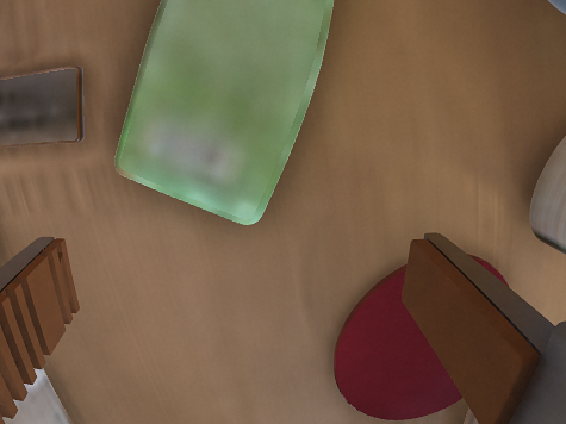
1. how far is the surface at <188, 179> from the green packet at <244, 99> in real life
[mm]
28
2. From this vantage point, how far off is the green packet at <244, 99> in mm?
106
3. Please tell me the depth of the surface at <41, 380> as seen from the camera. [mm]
136
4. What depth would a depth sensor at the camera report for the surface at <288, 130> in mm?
109
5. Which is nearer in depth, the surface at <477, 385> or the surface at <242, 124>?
surface at <477, 385>
